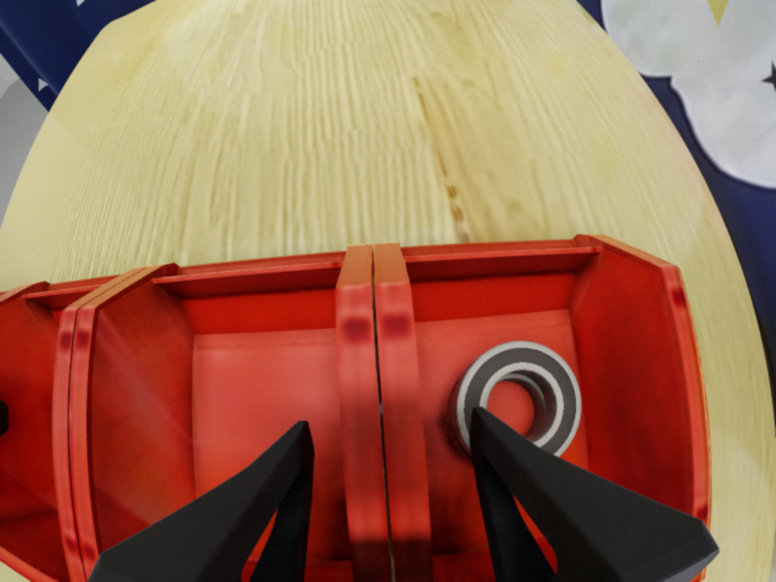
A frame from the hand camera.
relative position of pixel <96, 148> wrt fingertips in gripper coords
(A) right: 25 centimeters, down: 11 centimeters, forward: 18 centimeters
(B) right: 25 centimeters, up: 11 centimeters, forward: 18 centimeters
(C) left: 25 centimeters, down: 11 centimeters, forward: 18 centimeters
(D) left: 25 centimeters, up: 11 centimeters, forward: 18 centimeters
=> (D)
how much further does the gripper need to advance to be level with the silver black bearing seen at <524, 362>
(A) 1 centimeter
(B) 6 centimeters
(C) 3 centimeters
(D) 2 centimeters
=> (C)
what's the side-to-side gap from the fingers to the silver black bearing seen at <524, 362>
(A) left: 6 centimeters
(B) right: 6 centimeters
=> (B)
Tool tip moves 29 centimeters along its heading. Still short of pixel <264, 146> afterwards?
(A) No
(B) Yes
=> (A)
Does pixel <4, 364> lie closer than 40 centimeters to the tips of the claw?
(A) Yes
(B) No
=> (A)
